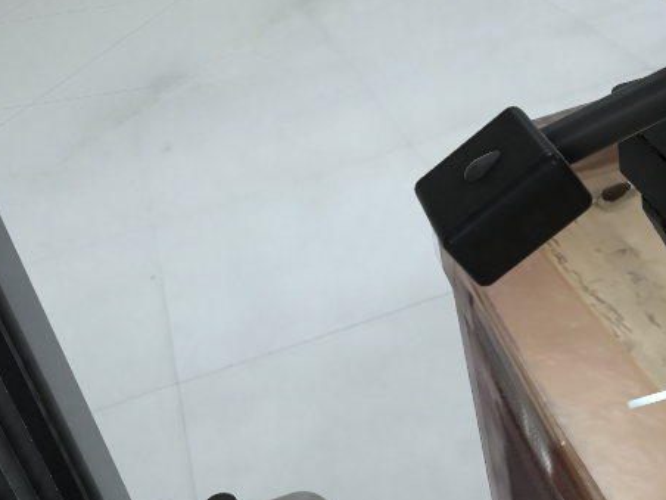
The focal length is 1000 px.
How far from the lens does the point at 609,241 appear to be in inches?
20.03

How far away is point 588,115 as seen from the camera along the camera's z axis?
28.6 centimetres

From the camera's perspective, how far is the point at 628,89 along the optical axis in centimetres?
28.7

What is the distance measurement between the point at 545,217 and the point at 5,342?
0.567 m

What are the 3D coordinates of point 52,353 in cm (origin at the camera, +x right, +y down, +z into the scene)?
(-23.4, 8.6, 84.8)

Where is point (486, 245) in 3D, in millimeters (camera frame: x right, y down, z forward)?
(43, -1, 280)

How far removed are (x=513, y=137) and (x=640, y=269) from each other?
220 millimetres

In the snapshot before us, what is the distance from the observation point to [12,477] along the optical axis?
31.93 inches

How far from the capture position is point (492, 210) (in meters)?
0.276

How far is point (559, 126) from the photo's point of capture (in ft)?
0.943

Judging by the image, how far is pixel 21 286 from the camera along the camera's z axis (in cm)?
81.4

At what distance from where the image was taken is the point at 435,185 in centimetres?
30.2

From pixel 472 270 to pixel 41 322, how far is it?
631 millimetres

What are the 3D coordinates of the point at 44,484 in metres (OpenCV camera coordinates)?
(-0.239, 0.195, 0.840)

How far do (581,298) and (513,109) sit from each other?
0.195 m

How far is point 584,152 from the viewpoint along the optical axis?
287mm
